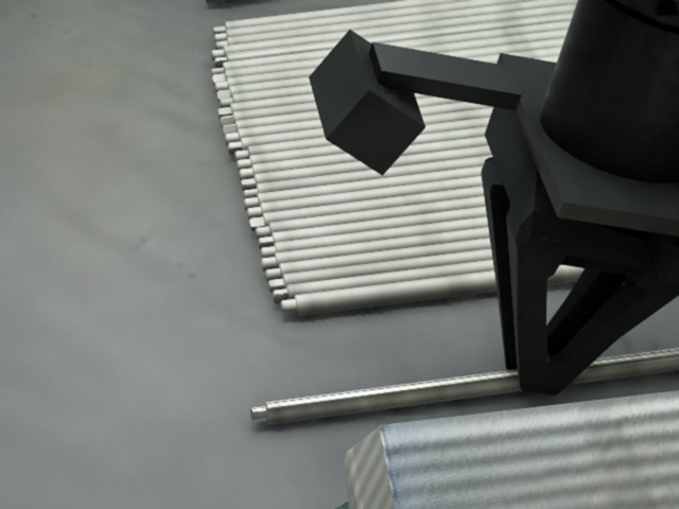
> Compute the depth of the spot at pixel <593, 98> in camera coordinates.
82.1 cm
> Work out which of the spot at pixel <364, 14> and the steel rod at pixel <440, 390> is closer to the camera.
The steel rod at pixel <440, 390>
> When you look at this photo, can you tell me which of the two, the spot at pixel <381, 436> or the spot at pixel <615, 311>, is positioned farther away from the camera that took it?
The spot at pixel <615, 311>
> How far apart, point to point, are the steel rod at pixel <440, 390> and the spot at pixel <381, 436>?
25.1 cm
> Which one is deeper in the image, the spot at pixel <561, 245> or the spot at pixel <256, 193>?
The spot at pixel <256, 193>
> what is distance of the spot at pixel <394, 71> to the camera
81.7 cm
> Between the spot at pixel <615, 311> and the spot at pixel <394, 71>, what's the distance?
12.4 cm
